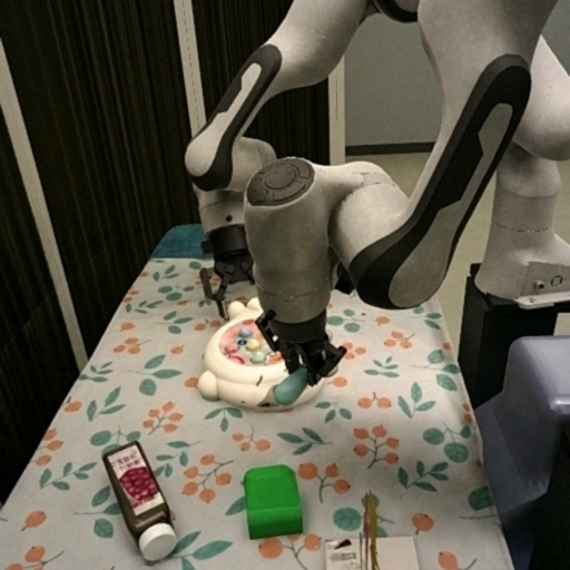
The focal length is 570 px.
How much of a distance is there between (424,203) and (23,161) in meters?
1.23

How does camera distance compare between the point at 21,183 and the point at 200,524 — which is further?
the point at 21,183

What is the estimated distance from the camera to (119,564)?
67.4 centimetres

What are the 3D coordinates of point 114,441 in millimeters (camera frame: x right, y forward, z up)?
(-253, 853, -232)

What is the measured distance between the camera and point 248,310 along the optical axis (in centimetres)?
107.3

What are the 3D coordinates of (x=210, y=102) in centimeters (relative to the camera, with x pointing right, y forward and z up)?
(-24.2, 188.0, 59.5)

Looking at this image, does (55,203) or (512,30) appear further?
(55,203)

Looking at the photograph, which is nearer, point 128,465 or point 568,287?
point 128,465

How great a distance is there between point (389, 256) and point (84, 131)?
1275 mm

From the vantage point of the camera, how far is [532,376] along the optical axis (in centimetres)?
94.4

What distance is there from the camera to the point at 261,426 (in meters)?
0.86

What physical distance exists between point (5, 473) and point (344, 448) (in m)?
0.92

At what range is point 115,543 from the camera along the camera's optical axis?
0.70m

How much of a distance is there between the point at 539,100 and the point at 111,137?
1.17 m

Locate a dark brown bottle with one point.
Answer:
[151,504]

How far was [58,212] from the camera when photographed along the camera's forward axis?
155.9cm

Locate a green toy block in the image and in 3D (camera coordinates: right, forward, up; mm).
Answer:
(266, 513), at (-22, 683, -272)

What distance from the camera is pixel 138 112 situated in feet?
5.57

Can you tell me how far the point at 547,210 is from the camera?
1025mm

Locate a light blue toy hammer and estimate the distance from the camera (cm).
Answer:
(285, 396), 77.9 cm
